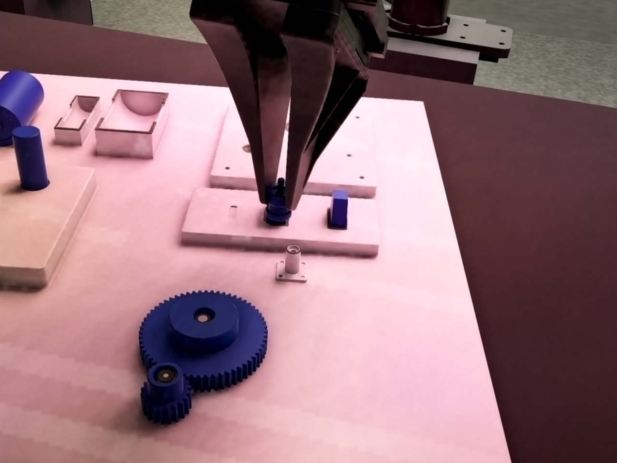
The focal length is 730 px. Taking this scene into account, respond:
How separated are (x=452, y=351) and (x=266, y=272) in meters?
0.113

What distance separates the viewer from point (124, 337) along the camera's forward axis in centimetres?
36.4

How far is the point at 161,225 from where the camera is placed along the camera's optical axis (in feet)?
1.454

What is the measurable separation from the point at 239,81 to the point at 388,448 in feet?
0.579

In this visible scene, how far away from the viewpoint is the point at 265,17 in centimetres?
31.7

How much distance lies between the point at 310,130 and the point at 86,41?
0.433m

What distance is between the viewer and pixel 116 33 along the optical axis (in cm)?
71.3

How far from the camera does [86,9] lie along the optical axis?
0.939 m

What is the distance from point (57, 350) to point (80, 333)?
0.048ft

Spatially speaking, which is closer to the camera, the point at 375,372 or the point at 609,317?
the point at 375,372

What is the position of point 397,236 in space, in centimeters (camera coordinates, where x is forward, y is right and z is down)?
(45.1, 5.5, 0.3)

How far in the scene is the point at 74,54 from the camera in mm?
663

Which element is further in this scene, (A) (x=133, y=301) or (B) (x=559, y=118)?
(B) (x=559, y=118)

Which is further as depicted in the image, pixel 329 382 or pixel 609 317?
pixel 609 317

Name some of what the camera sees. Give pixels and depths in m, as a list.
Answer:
- blue upright block [342,196]: 0.436 m
- large blue gear [239,339]: 0.354 m
- blue cylinder [27,170]: 0.433 m

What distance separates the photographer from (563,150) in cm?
57.4

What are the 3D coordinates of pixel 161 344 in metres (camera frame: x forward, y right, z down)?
(0.348, -0.070, 0.054)

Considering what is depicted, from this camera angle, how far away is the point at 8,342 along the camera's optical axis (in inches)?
13.98
